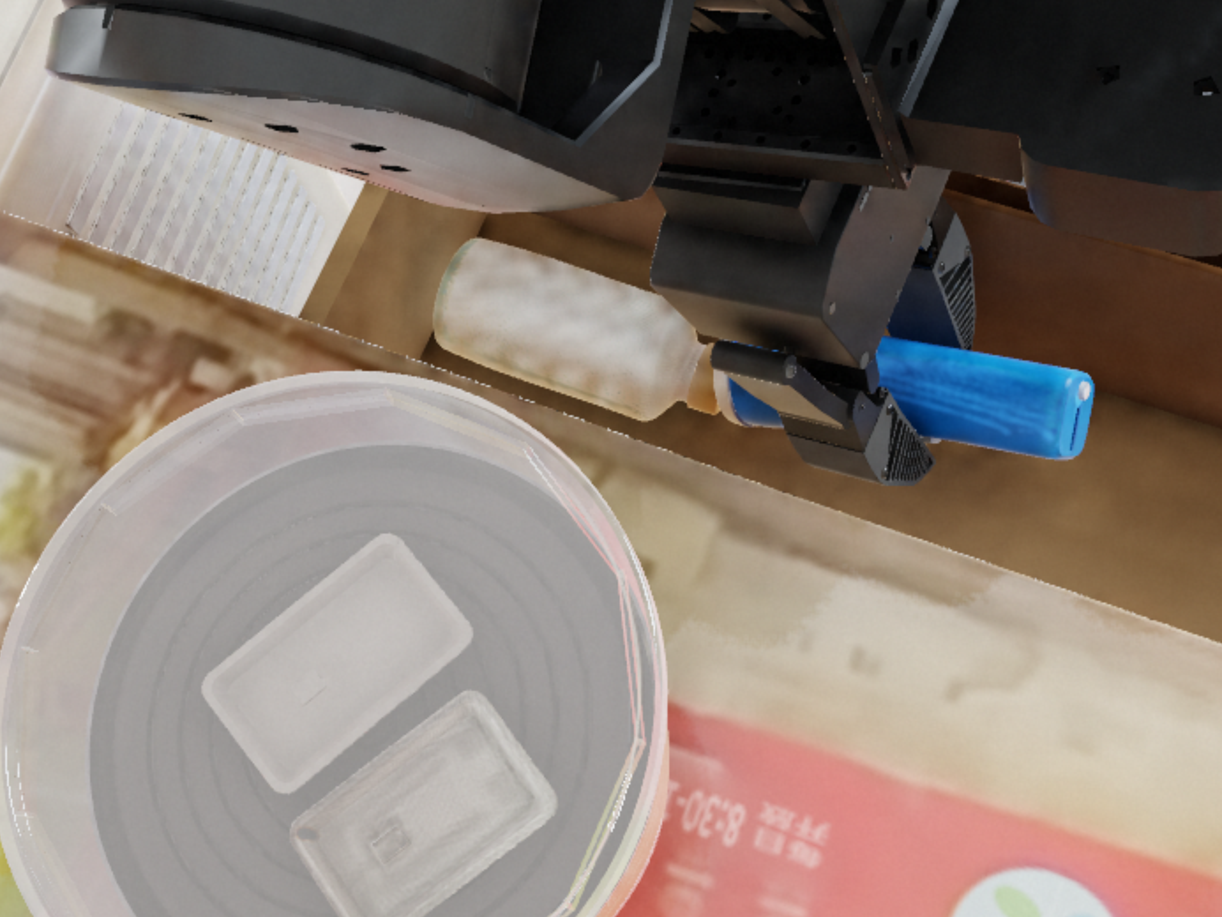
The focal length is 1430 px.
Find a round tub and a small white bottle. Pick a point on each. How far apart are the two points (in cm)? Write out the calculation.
Round tub: pixel (482, 430), depth ≈ 29.3 cm
Small white bottle: pixel (636, 363), depth ≈ 55.4 cm
Gap across the image ≈ 4.9 cm
Depth gap = 55.4 − 29.3 = 26.1 cm
Total distance = √(gap across the image² + depth gap²) = √(4.9² + 26.1²) = 26.6 cm
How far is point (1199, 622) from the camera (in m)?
0.544
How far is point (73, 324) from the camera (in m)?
0.465
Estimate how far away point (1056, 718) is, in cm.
38.9
